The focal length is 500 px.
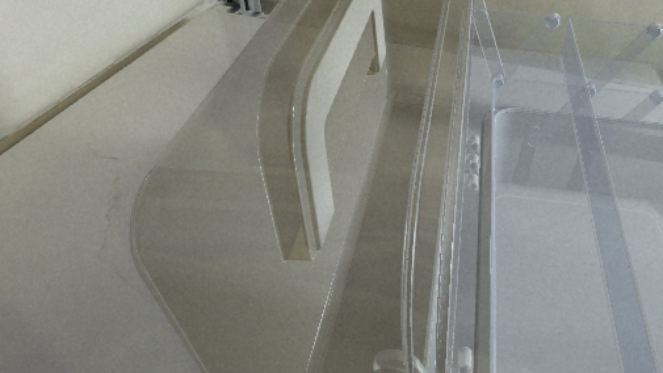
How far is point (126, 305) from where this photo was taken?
333 millimetres

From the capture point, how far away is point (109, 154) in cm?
44.1

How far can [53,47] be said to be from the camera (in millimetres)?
488

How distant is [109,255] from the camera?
363mm

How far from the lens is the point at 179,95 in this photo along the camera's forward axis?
499mm

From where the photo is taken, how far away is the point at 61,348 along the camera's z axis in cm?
31.6

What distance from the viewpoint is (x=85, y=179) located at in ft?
1.379

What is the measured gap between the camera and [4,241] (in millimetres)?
380

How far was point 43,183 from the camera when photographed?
1.379 feet
